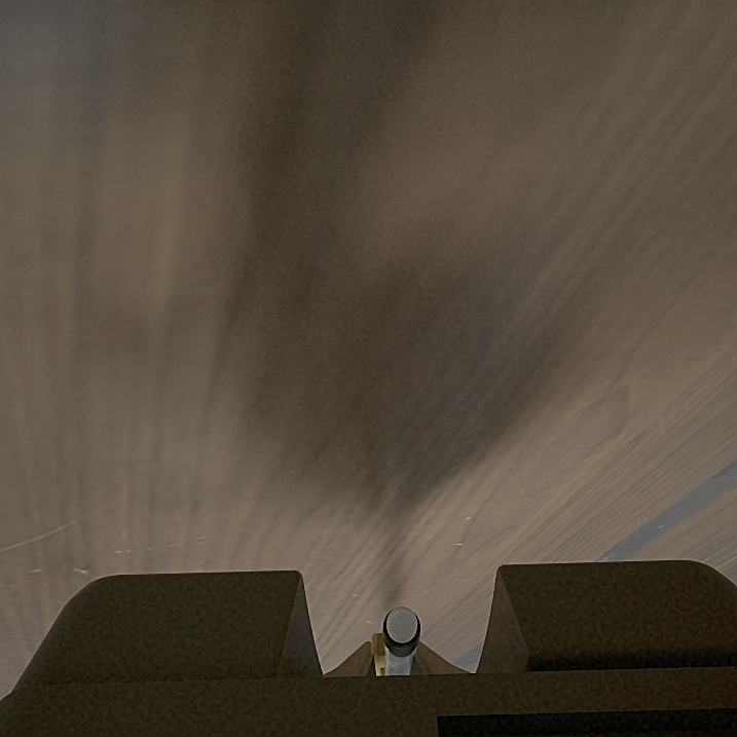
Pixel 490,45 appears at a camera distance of 8.1 centimeters.
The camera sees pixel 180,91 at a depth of 7.8 centimeters.
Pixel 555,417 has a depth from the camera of 16.5 centimeters.
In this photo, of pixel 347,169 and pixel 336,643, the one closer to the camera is pixel 347,169.
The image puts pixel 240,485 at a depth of 16.0 centimeters.
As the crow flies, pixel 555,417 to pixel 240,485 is 9.0 centimeters.
